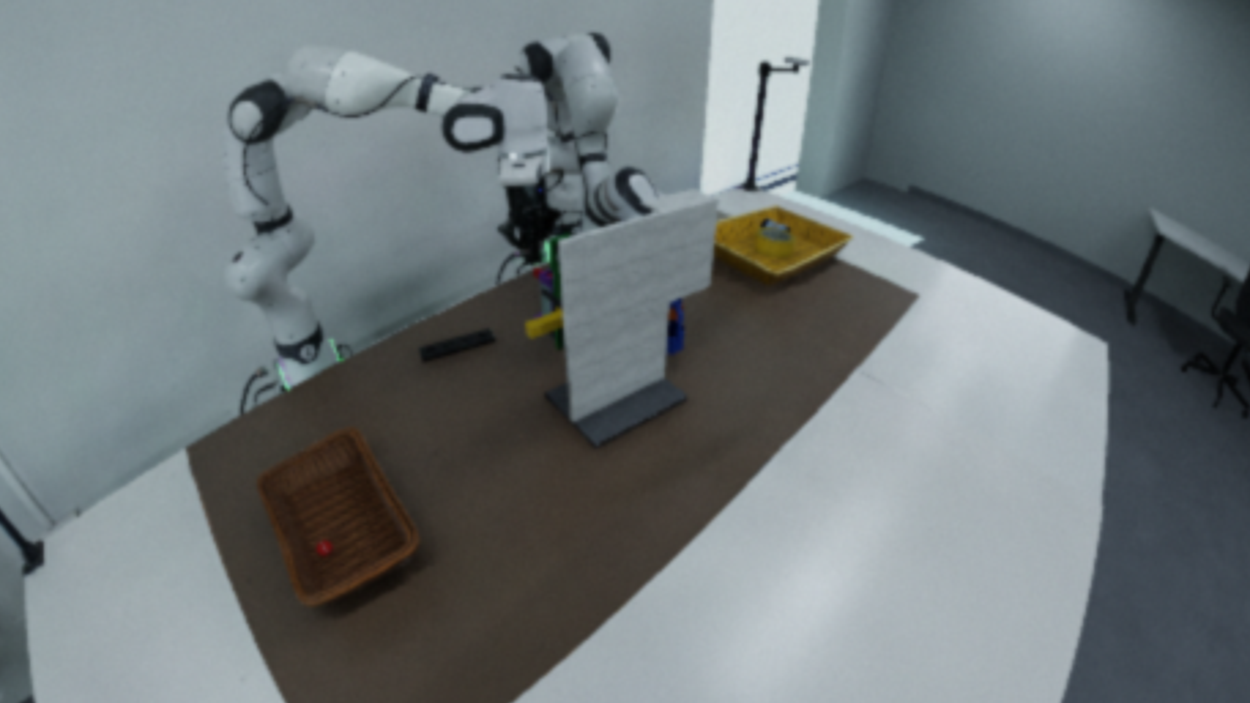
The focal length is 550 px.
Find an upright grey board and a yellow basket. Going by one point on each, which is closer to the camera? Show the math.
Upright grey board: at (674, 261), depth: about 87.4 cm
Yellow basket: at (824, 242), depth: about 152.3 cm
Depths: 87.4 < 152.3
Closer to the camera: upright grey board
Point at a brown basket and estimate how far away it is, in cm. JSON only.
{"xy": [365, 504], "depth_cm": 75.3}
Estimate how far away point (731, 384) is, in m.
1.030
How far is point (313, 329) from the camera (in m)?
1.071
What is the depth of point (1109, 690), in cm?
105.1
